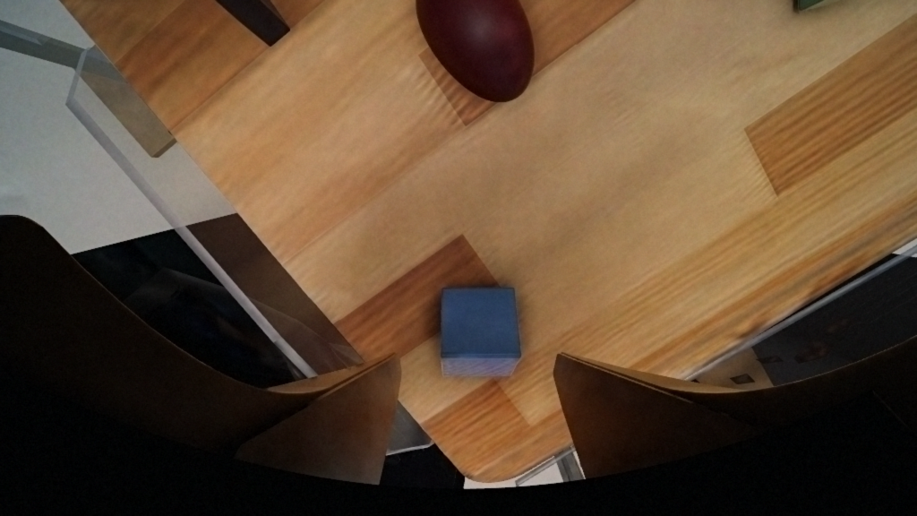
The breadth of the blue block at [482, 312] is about 3cm.
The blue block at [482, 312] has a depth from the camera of 14cm.
